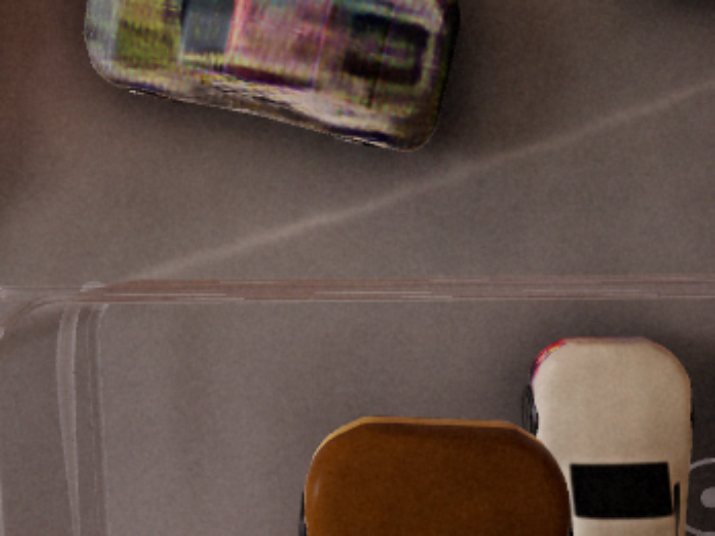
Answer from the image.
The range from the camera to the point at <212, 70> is 0.13 m.
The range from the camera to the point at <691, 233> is 0.15 m.
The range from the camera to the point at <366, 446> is 0.09 m.
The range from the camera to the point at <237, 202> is 0.15 m.
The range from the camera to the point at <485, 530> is 0.09 m.
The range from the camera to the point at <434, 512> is 0.09 m.
